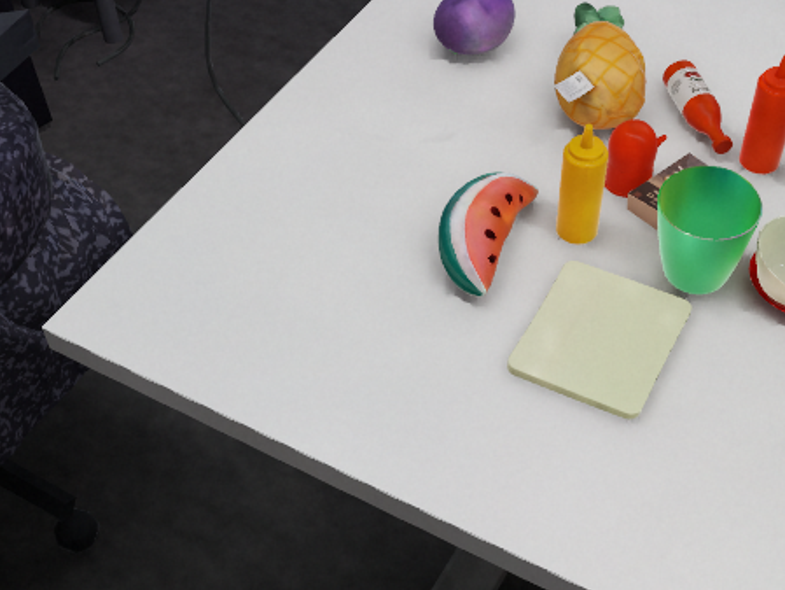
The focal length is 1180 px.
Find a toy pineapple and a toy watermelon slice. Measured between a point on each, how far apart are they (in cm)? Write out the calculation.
Toy pineapple: pixel (593, 90), depth ≈ 102.3 cm
Toy watermelon slice: pixel (467, 238), depth ≈ 92.5 cm
Offset across the image ≈ 17.6 cm
Depth offset = 102.3 − 92.5 = 9.8 cm
Straight-line distance = √(offset across the image² + depth offset²) = √(17.6² + 9.8²) = 20.1 cm
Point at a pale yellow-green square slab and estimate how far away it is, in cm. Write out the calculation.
Position in the image: (623, 333)
Opposite edges: (536, 313), (664, 363)
Apparent span = √((664 − 536)² + (363 − 313)²) = 137 px
Real span ≈ 10.4 cm
Depth = focal length × real span / apparent span = 1180 × 10.4 / 137 = 89.6 cm
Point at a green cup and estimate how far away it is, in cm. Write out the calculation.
Position in the image: (694, 242)
Opposite edges: (709, 166), (709, 291)
Apparent span = 291 − 166 = 125 px
Real span ≈ 9.8 cm
Depth = focal length × real span / apparent span = 1180 × 9.8 / 125 = 92.5 cm
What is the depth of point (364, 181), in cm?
103.9
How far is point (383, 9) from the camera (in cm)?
121.2
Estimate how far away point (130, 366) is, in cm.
90.8
